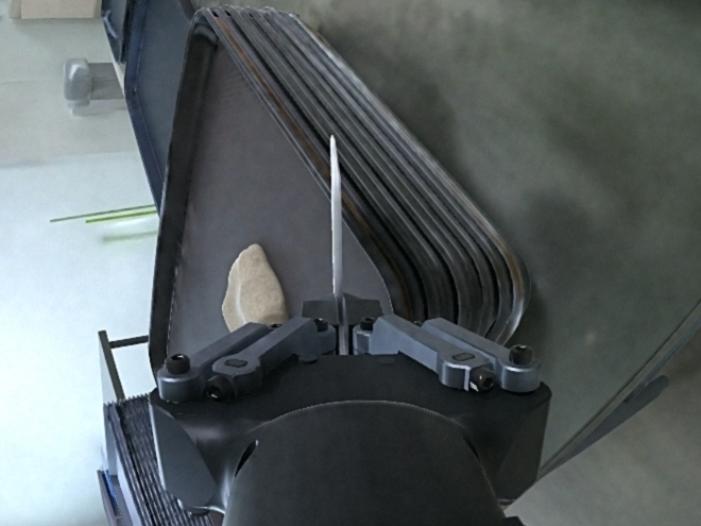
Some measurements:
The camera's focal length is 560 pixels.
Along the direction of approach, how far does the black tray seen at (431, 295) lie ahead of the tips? 4.7 centimetres.
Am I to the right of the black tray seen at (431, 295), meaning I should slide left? No.
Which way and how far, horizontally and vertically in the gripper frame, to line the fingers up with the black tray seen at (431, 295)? Right by 5.0 centimetres, down by 1.4 centimetres.
